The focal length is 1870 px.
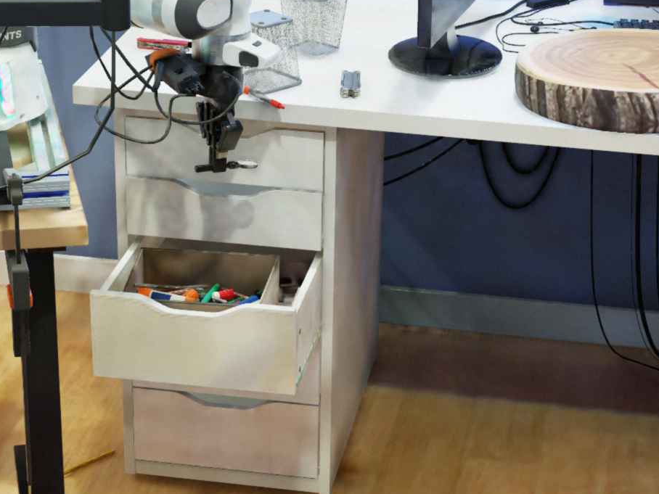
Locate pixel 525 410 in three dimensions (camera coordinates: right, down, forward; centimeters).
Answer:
(37.2, 31.1, 355.2)

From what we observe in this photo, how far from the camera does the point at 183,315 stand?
2.866m

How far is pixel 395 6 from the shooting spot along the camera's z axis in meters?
3.424

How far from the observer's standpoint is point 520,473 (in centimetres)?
333.7

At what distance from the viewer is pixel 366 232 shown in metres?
3.406

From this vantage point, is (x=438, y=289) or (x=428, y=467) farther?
(x=438, y=289)

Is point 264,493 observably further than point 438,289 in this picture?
No

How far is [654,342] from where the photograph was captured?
3789 millimetres

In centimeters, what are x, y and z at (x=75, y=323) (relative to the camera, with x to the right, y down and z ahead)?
(-52.3, 15.8, 384.6)

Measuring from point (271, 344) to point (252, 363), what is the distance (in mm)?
45

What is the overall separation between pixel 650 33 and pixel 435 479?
34.26 inches

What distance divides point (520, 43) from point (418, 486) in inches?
31.33

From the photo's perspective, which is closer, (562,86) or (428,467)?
(562,86)

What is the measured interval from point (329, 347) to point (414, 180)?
73.5 cm

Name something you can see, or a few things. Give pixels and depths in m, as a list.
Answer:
- gray mesh pen holder (318, 48): 3.117 m
- open drawer (152, 337): 2.890 m

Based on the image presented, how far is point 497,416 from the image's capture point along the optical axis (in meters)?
3.529

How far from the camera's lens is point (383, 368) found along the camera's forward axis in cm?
369.7

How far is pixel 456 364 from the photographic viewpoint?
12.199ft
